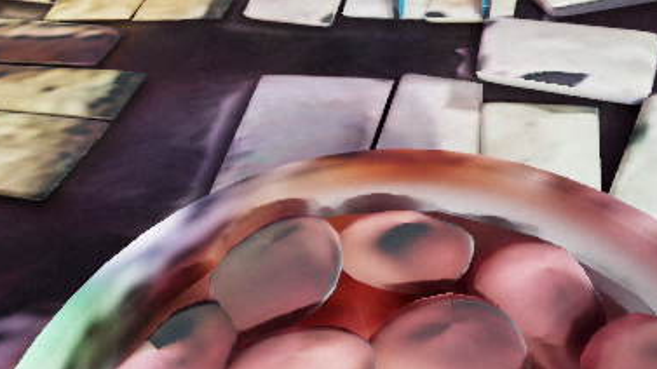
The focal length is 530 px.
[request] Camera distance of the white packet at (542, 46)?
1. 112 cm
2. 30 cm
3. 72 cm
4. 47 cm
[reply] 4
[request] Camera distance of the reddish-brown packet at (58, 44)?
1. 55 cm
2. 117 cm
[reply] 1
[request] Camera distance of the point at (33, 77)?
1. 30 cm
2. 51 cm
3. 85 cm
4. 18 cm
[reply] 2
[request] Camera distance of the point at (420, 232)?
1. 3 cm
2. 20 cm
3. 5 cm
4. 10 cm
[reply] 2
